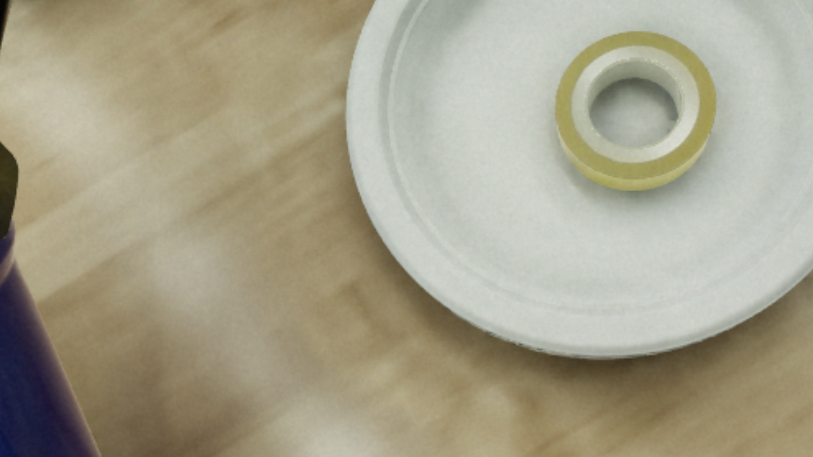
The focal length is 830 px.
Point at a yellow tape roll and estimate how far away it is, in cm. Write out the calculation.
Location: (670, 150)
Edges: (555, 110), (715, 110)
Span in the image = 715 - 555 = 160 px
Actual span ≈ 4.5 cm
Depth = focal length · actual span / span in the image = 830 · 4.5 / 160 = 23.3 cm
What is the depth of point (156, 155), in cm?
29.5
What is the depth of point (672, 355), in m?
0.25
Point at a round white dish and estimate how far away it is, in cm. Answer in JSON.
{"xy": [508, 212], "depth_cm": 25.5}
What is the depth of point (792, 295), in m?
0.25
